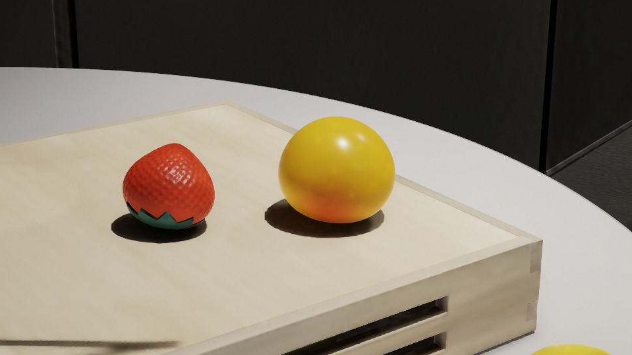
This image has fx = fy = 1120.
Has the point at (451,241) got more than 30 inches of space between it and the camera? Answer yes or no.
No.
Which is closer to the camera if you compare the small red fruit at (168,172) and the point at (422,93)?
The small red fruit at (168,172).
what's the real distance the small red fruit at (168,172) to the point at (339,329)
4.8 inches.
